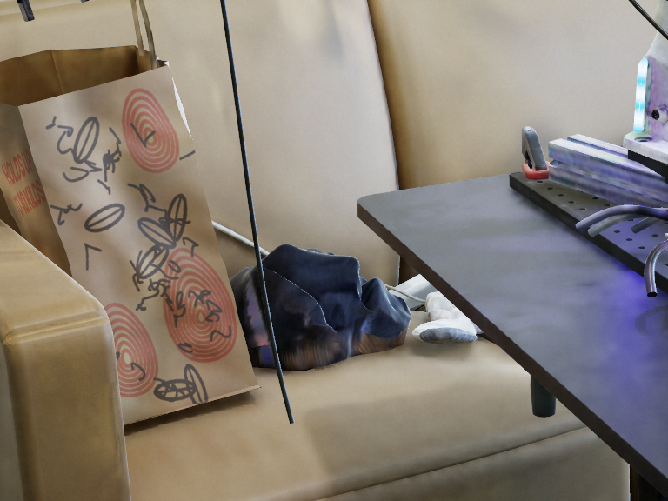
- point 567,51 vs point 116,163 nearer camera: Point 116,163
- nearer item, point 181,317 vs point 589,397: Point 589,397
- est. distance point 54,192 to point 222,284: 0.21m
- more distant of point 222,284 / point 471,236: Point 222,284
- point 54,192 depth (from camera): 2.04m
